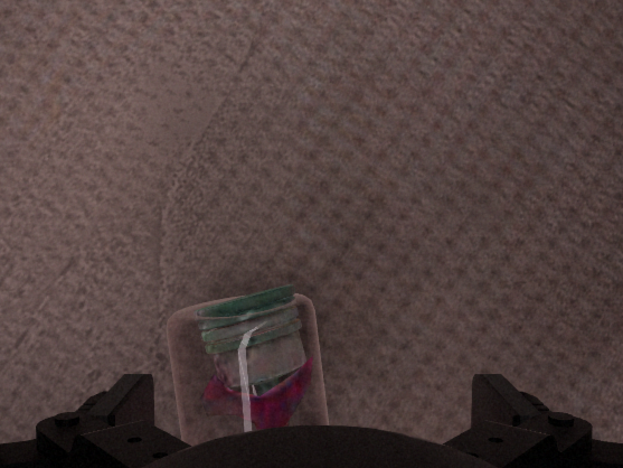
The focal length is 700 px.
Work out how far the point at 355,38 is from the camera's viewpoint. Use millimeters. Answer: I'd estimate 292 millimeters.
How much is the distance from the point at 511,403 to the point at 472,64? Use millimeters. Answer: roughly 174 millimeters
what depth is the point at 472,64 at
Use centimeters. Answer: Maybe 29.3 centimeters.
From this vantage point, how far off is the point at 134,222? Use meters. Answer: Approximately 0.296 meters.
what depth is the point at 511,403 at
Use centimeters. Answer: Roughly 15.8 centimeters from the viewpoint.
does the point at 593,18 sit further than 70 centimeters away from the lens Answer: Nope.
